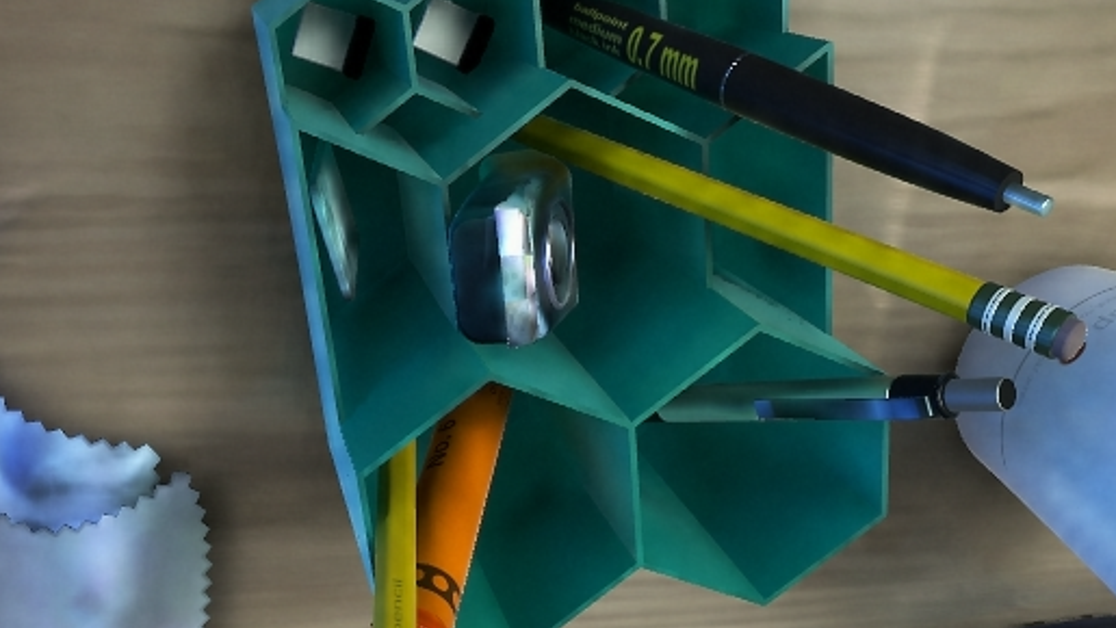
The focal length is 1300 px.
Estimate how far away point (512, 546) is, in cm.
28.5
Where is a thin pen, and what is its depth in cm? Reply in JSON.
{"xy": [859, 401], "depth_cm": 24.1}
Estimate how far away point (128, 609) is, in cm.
31.8
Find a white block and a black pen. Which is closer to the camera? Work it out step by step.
White block: at (323, 44), depth ≈ 27.9 cm
Black pen: at (789, 89), depth ≈ 22.6 cm
Comparison: 22.6 < 27.9
Answer: black pen
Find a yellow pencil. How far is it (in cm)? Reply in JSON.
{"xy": [904, 276], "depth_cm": 21.7}
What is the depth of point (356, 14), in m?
0.283
